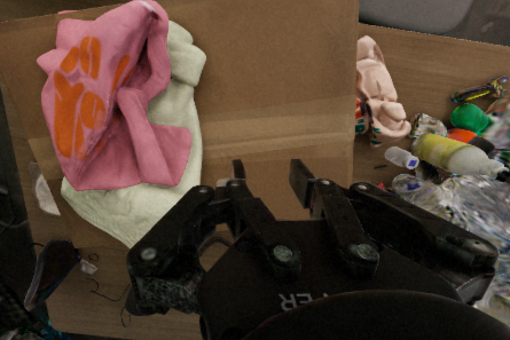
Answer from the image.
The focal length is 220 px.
If the hand keeps moving straight where it points, how far until the fingertips are level with the pink shirt at (81,120)?
Around 6.7 cm.
Where's the spot at pixel (353,88) relative to you, gripper frame, all three ways?
Right by 13.5 cm, up by 5.3 cm, forward by 14.1 cm.
Move the jaws to point at the pink shirt at (81,120): how far each way?
Left by 18.1 cm, up by 2.6 cm.
Compute the x-y correction (tool frame, no approach) needed to point the gripper at the spot at pixel (280,194).
Right by 5.3 cm, down by 10.5 cm.
How far must the arm move sideways so the gripper is aligned with the spot at pixel (30,140)?
Left by 31.7 cm.
gripper pushed 21 cm where it points... still short of the spot at pixel (280,194)?
Nope.
